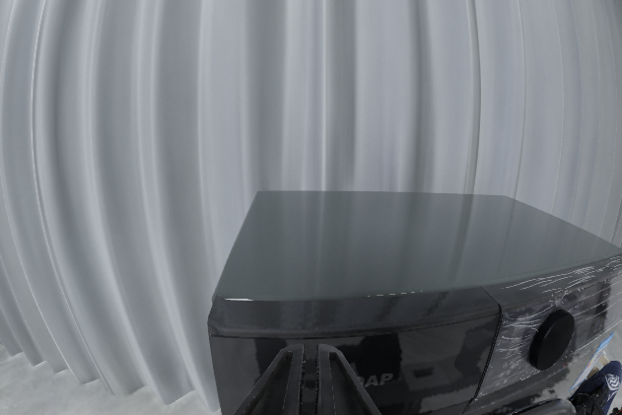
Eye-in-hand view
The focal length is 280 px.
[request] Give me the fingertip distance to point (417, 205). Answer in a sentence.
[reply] Measured at the fingertips, my distance to point (417, 205) is 40.9 centimetres.
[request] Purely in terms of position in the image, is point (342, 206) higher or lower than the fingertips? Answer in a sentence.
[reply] In the image, point (342, 206) appears higher than the fingertips.
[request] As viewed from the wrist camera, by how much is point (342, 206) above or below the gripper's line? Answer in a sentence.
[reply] Relative to where the jaws point in the wrist view, point (342, 206) is 5.5 centimetres up.
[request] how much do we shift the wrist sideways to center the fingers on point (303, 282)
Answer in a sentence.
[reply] The left/right displacement of point (303, 282) relative to the tool tip is 0.8 centimetres left.
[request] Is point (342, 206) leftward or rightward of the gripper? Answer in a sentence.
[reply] To grasp point (342, 206), the jaws have to slide right.
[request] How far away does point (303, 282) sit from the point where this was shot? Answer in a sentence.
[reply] The distance between the lens and point (303, 282) is 21.6 centimetres.
